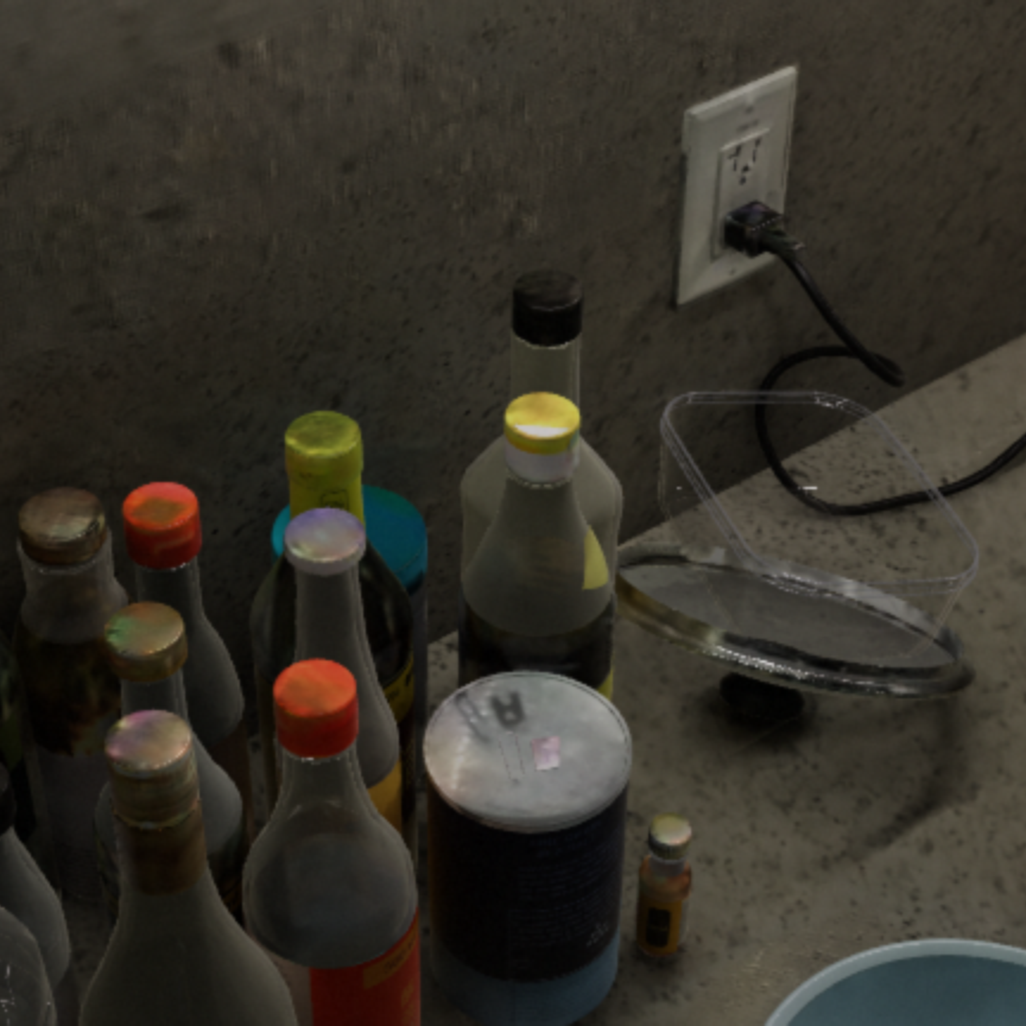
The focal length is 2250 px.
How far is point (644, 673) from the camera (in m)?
1.153
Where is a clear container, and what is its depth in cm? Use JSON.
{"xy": [818, 523], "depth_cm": 120.5}
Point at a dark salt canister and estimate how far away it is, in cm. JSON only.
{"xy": [535, 751], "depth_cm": 92.3}
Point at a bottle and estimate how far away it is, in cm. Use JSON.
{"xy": [542, 616], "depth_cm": 94.4}
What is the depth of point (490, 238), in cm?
103.5
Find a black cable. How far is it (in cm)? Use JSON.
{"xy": [894, 381], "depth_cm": 111.9}
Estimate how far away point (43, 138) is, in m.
0.854
